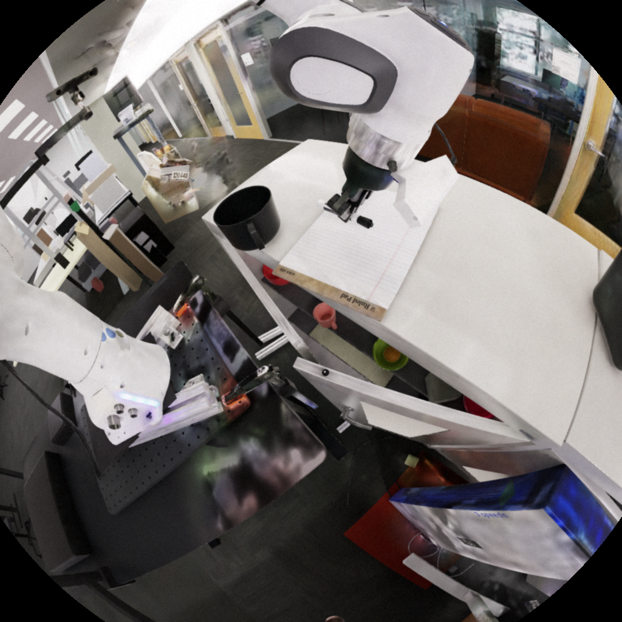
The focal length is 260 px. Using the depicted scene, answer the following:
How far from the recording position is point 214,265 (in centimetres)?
212.4

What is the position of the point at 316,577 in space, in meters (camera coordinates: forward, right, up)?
(0.835, 0.031, -1.412)

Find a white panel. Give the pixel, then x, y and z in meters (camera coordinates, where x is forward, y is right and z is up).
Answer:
(343, 389), at (0.426, 0.056, -0.134)

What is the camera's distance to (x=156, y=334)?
1.485 ft

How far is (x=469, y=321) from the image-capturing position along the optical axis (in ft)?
1.089

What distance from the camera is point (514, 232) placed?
0.384m

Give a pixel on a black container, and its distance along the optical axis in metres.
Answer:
[248,206], 0.534 metres

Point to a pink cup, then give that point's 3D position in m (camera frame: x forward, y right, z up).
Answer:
(323, 316), at (0.793, 0.038, -0.018)

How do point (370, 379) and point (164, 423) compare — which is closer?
point (164, 423)

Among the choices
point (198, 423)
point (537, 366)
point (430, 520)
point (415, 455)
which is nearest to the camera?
point (537, 366)

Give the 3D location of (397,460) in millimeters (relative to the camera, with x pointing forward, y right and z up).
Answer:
(1098, 438, -757)

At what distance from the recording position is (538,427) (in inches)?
8.98

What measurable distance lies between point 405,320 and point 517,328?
18.6cm

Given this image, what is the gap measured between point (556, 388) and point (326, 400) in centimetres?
120.4

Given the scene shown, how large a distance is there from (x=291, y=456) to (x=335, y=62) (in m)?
0.455

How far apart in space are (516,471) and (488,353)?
43.8cm

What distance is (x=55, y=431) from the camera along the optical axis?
39.9cm

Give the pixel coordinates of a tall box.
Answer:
(461, 517)

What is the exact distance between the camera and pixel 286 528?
1025 millimetres

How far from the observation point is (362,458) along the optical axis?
45.24 inches

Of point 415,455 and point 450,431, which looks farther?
point 415,455
